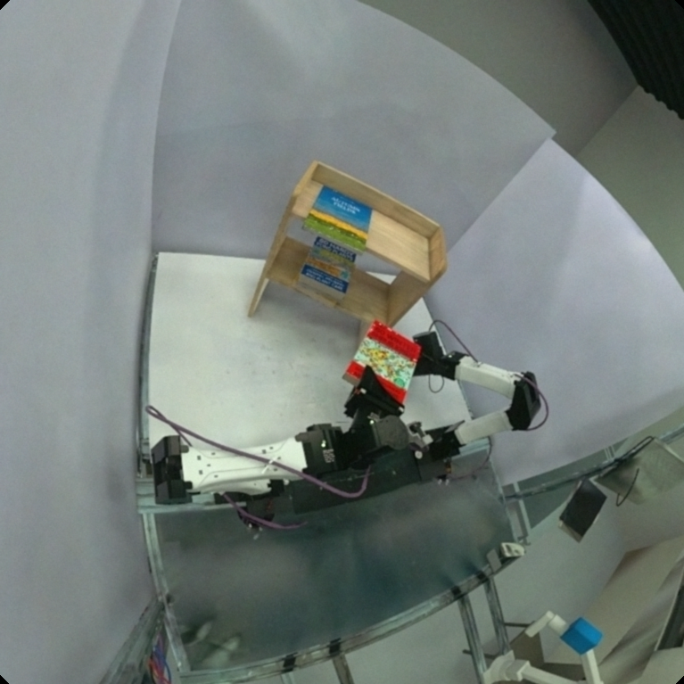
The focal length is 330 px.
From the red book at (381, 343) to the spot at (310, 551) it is 55.6 centimetres.
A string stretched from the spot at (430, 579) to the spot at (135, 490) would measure 85.1 centimetres.
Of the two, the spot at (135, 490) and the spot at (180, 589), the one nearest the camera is the spot at (180, 589).
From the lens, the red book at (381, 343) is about 73.4 centimetres away.
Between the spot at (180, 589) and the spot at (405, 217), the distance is 110.6 centimetres.
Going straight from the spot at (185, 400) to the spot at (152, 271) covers 49.2 centimetres.
